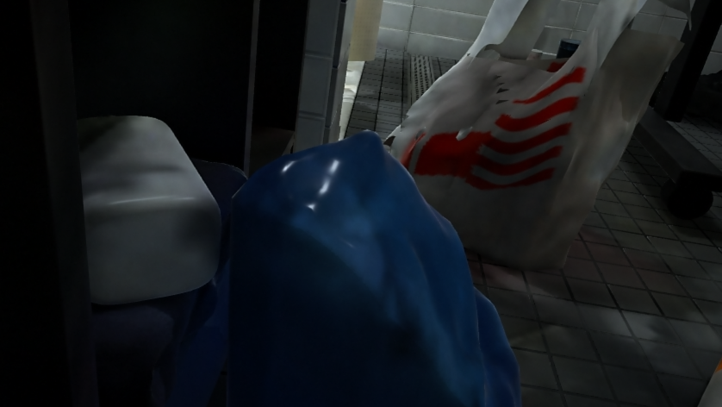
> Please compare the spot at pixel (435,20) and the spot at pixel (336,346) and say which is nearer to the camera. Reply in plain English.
The closer one is the spot at pixel (336,346).
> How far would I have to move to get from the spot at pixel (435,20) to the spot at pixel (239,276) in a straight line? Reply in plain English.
Close to 60in.
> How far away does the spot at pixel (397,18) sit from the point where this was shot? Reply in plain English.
It's about 67in away.
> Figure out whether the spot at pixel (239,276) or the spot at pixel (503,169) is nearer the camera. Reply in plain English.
the spot at pixel (239,276)
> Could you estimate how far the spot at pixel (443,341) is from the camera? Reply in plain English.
Roughly 11in from the viewpoint.
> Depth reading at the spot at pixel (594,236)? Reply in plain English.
Around 33in.
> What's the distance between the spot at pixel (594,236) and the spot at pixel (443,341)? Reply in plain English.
Approximately 25in.
